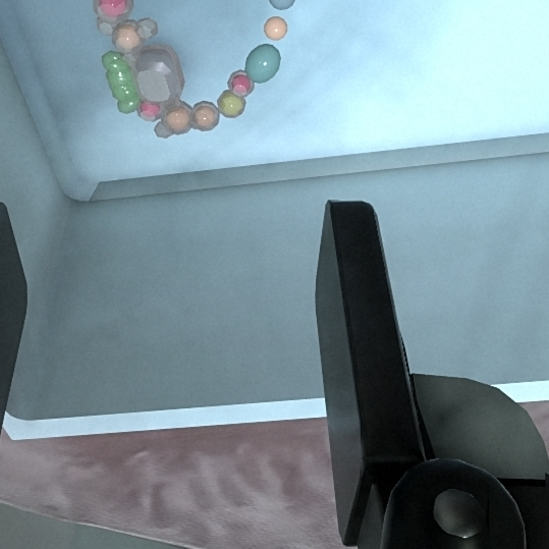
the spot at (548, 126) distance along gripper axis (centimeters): 14
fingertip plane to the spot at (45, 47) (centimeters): 14
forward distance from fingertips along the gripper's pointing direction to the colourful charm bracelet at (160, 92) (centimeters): 13
